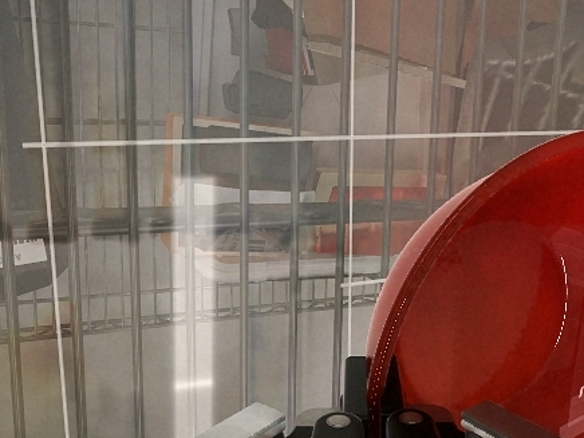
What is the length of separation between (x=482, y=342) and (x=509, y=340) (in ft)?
0.044

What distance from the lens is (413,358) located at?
23.4cm

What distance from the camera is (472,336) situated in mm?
242

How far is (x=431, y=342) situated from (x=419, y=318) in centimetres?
1.2

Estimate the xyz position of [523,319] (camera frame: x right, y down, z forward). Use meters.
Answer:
(0.094, 0.041, 0.249)

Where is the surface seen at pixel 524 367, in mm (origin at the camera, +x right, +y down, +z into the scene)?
(97, 62, 255)

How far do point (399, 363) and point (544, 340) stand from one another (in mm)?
70

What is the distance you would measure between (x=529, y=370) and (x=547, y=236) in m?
0.058

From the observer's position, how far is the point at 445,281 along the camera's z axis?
23.2 centimetres

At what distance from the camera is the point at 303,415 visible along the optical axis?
0.165 m

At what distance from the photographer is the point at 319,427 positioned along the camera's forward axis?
149 millimetres

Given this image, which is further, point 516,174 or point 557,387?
point 557,387

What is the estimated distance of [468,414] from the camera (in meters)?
0.145

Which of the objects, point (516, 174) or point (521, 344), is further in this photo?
point (521, 344)

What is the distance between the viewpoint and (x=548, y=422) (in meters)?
0.253

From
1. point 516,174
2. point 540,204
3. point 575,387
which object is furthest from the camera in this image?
point 575,387

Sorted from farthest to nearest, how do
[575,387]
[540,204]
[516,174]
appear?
[575,387] > [540,204] > [516,174]

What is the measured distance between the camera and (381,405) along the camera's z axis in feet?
0.532

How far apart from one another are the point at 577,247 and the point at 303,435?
0.491ft

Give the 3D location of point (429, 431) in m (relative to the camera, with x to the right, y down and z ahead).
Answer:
(0.032, 0.049, 0.144)

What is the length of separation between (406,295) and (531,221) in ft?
0.331

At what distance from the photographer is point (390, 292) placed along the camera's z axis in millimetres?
184

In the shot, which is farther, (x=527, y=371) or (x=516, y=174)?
(x=527, y=371)
